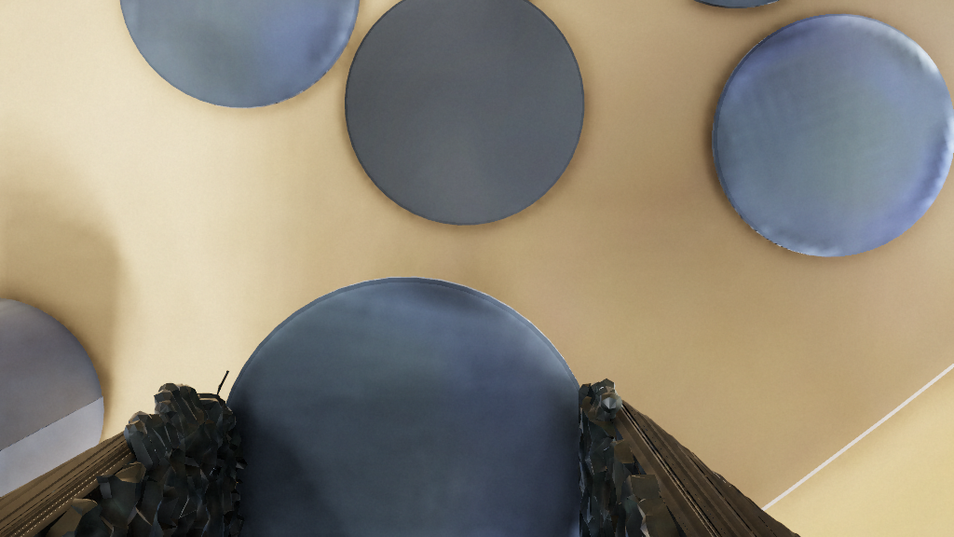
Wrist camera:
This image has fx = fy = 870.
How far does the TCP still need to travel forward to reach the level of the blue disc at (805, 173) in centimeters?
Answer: around 6.5 centimetres
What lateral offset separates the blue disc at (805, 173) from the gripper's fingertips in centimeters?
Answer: 6.2 centimetres right
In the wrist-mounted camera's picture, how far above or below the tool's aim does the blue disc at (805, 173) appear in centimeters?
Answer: 0.3 centimetres up
